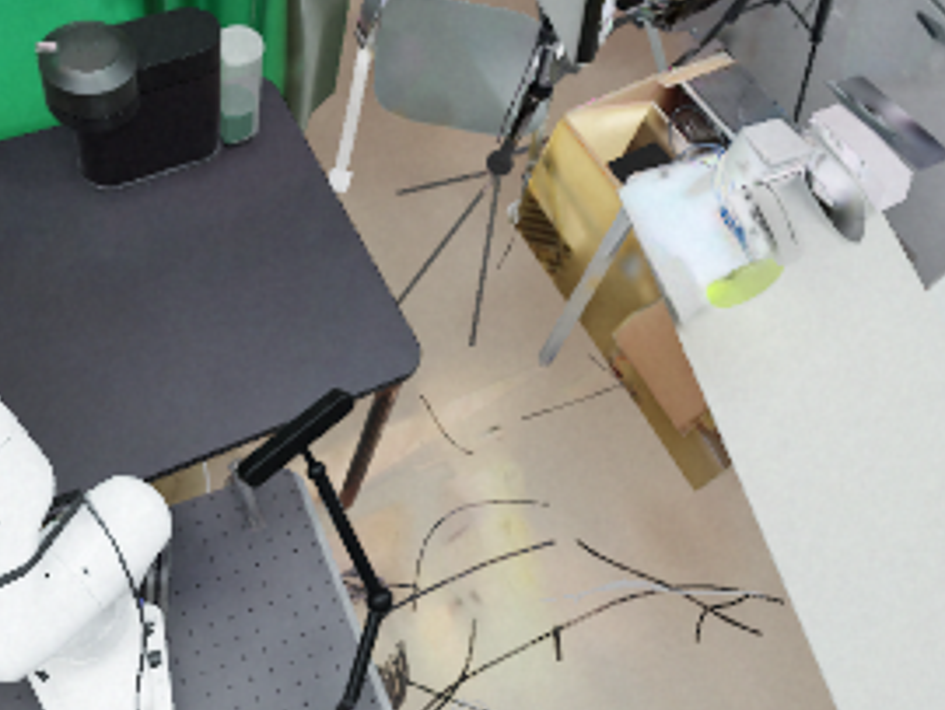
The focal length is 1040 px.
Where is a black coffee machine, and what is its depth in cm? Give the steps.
Location: (145, 117)
Edges: (56, 120), (220, 66)
Size in the image = √((220 − 56)² + (120 − 66)²) = 173 px
True size ≈ 27.2 cm
Depth = focal length × true size ÷ size in the image = 1040 × 27.2 ÷ 173 = 163.5 cm
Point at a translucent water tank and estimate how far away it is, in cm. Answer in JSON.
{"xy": [246, 85], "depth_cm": 178.1}
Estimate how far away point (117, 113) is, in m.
1.628
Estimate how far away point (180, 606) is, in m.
1.501
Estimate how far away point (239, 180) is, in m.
1.889
